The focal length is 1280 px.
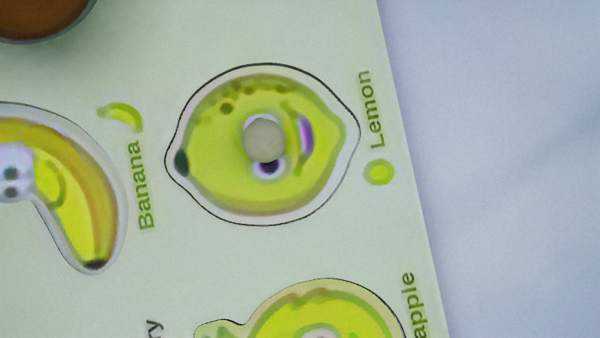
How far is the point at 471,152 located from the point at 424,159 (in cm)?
1.4

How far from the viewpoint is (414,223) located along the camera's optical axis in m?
0.377

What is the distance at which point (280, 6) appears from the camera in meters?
0.386

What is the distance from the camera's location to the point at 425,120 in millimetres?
389

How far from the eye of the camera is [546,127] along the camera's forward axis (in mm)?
390

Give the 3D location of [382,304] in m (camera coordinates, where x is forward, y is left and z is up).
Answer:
(0.372, -0.024, -0.040)

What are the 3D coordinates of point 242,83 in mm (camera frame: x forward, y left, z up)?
(381, 17, 26)

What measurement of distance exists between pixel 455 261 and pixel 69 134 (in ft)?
0.400

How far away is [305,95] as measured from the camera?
1.251ft

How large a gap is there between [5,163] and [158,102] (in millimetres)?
49

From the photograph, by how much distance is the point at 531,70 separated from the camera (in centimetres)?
39.3

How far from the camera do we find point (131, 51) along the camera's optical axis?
0.382 m

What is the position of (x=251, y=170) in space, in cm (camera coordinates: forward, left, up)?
(37.7, 1.4, -0.1)

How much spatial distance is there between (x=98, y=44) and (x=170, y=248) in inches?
2.57

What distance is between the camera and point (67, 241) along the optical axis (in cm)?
37.6

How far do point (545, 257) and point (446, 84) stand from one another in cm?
6.0

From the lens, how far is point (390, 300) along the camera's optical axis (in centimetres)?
37.3
